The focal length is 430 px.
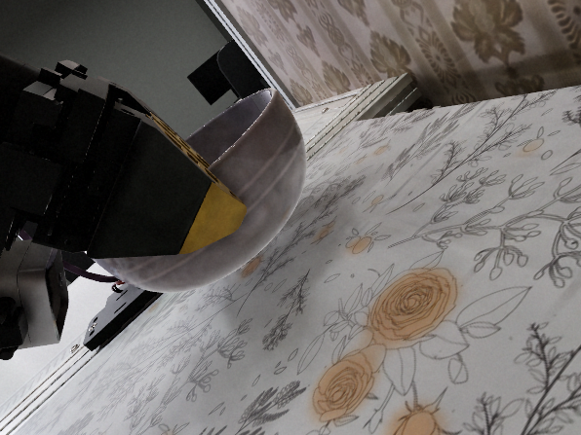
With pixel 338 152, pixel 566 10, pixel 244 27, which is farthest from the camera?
pixel 244 27

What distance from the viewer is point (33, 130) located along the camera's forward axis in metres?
0.142

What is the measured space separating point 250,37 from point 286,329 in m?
0.632

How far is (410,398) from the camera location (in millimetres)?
137

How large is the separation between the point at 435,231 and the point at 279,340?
92 mm

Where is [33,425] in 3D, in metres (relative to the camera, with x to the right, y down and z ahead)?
(-0.213, 0.173, 0.363)

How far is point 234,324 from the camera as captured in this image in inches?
10.30

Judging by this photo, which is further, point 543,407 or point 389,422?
point 389,422

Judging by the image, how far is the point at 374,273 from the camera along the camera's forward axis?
20.5 cm

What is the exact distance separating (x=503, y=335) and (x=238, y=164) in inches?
5.43

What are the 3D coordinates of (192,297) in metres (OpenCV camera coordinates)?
(-0.079, 0.064, 0.351)

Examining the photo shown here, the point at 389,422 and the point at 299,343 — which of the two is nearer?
the point at 389,422

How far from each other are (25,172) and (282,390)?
127 mm

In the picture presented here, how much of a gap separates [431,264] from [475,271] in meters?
0.023

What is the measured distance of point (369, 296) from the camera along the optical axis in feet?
0.635

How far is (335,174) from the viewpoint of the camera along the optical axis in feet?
1.156

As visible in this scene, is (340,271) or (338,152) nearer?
(340,271)

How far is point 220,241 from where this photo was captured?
22.3 cm

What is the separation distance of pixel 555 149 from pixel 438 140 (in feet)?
0.298

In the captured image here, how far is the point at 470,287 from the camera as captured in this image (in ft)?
0.516

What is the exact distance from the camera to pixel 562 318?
0.407 ft

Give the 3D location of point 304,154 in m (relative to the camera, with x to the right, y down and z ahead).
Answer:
(0.009, -0.038, 0.263)

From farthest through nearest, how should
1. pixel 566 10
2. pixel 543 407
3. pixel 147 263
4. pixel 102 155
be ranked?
pixel 566 10
pixel 147 263
pixel 102 155
pixel 543 407
